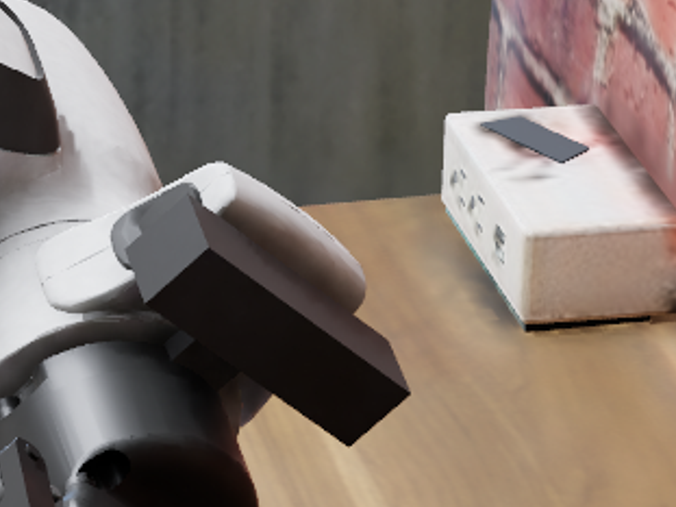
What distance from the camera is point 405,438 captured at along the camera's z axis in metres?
2.091

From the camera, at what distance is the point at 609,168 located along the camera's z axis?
2.233 meters

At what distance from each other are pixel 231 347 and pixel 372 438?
0.639 metres

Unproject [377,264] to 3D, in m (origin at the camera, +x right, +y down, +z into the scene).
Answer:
(0.017, 0.005, 2.251)

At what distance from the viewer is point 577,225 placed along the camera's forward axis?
2.174 m

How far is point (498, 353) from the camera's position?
216.7 cm

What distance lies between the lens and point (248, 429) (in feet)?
6.882

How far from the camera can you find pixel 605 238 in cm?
217.5

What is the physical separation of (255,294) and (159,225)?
3.4cm

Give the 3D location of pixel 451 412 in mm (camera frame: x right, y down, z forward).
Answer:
(47, 65, 2114)

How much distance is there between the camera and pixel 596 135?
2.268 meters

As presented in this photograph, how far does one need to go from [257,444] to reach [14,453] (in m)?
0.684

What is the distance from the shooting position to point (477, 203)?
2.243 meters
